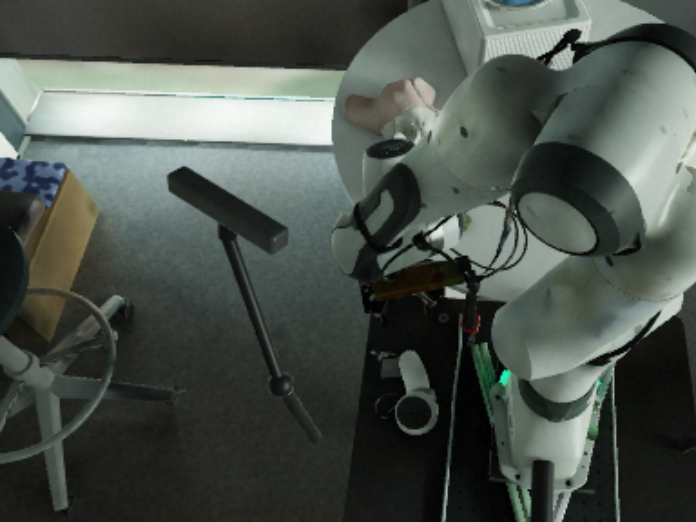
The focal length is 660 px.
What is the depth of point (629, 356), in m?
1.22
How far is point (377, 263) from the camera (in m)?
0.84
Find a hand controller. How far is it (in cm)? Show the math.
Location: (412, 414)
Edges: (403, 353), (408, 432)
Span in the image = √((408 - 403)² + (432 - 353)²) = 79 px
Actual span ≈ 14.3 cm
Distance = focal length × actual span / span in the image = 660 × 14.3 / 79 = 119.5 cm
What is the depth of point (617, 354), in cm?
83.4
